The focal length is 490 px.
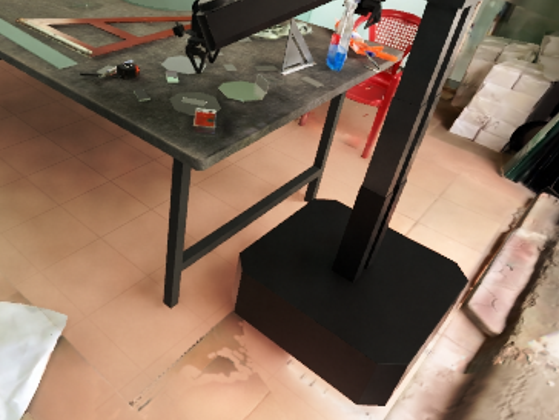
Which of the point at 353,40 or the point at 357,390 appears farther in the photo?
the point at 353,40

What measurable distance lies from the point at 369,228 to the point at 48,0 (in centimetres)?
169.2

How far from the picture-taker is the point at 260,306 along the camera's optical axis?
5.507ft

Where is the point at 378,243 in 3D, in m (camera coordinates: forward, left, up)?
(1.739, -0.311, -0.109)

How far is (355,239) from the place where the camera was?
163.5 centimetres

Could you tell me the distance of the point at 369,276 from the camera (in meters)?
1.762

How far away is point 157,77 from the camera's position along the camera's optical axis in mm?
1538

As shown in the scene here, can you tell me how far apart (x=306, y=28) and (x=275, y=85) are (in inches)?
23.07

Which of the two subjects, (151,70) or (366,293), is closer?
(151,70)

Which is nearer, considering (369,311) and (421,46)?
(421,46)

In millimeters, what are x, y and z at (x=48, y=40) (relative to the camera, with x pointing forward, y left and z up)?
(1652, 844, 626)

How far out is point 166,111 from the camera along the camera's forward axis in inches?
53.73

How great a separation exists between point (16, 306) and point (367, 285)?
122.1 cm

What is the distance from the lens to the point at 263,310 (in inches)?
65.97

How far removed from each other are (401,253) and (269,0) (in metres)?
1.125

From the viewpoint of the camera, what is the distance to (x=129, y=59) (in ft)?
5.332

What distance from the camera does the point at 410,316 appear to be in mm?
1655

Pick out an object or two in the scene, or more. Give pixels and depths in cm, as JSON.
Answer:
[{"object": "reddish-brown triangle square", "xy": [45, 30], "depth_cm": 168.0}, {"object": "grey set square", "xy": [291, 56], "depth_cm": 169.9}, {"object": "spray bottle", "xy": [337, 40], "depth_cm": 174.3}, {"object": "round glass plate", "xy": [172, 0], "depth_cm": 221.9}, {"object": "white sheet", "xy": [8, 356], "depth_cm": 146.6}]
